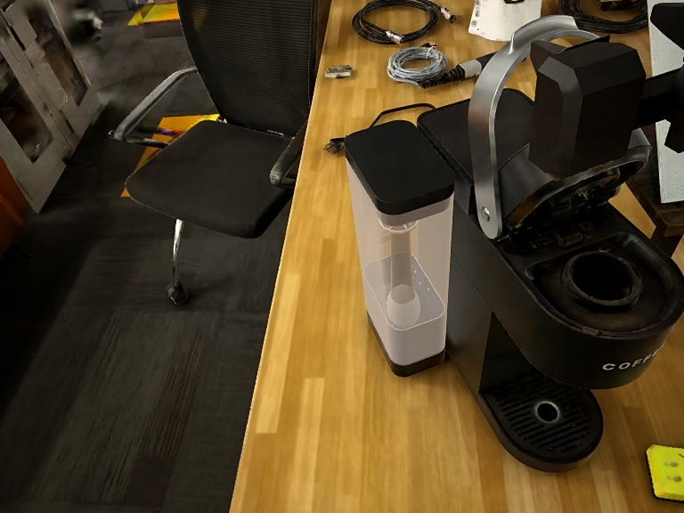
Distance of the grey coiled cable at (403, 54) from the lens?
1.21 m.

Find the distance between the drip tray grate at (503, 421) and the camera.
0.58 m.

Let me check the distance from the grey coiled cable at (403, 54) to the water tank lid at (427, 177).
0.86 m.

